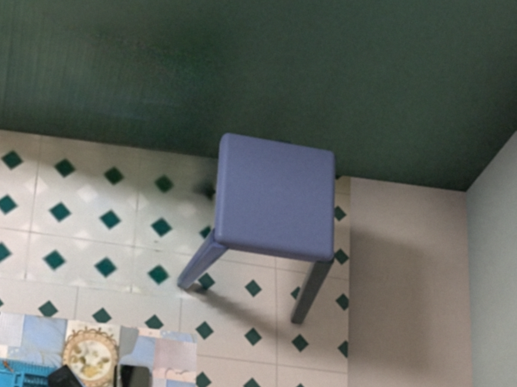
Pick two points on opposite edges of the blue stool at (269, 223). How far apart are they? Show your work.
Physical span ≈ 32.6 cm
Opposite edges: (215, 206), (334, 244)
Apparent span = √((334 - 215)² + (244 - 206)²) = 125 px
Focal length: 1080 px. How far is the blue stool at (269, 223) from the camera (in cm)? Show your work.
Depth = focal length · physical span / apparent span = 1080 · 32.6 / 125 = 281.7 cm
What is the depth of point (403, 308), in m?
3.29
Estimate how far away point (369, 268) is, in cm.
331.4
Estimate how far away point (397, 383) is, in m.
3.18
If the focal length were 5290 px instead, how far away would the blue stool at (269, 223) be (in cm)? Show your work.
Depth = focal length · physical span / apparent span = 5290 · 32.6 / 125 = 1379.6 cm
